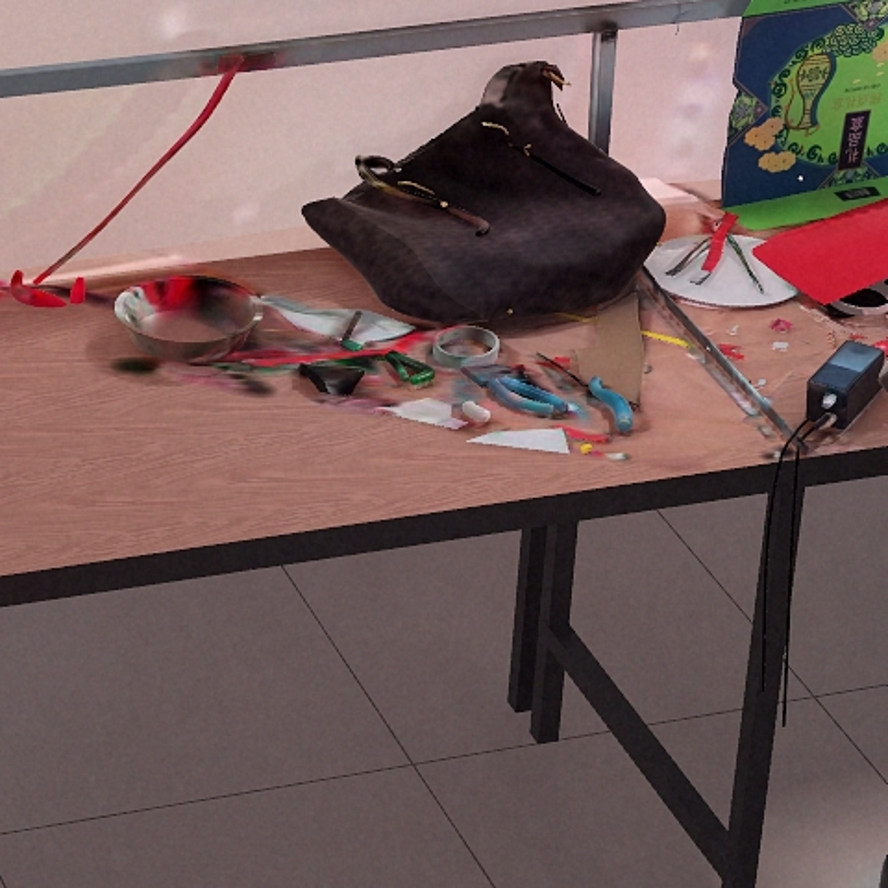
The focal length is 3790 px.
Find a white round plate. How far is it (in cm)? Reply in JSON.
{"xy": [720, 289], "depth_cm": 462.0}
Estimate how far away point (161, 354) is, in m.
4.396
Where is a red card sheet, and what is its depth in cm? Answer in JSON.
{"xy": [837, 272], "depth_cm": 463.1}
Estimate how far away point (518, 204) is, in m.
4.619
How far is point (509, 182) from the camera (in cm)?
465.5
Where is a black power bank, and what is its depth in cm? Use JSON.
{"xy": [848, 370], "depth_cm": 434.9}
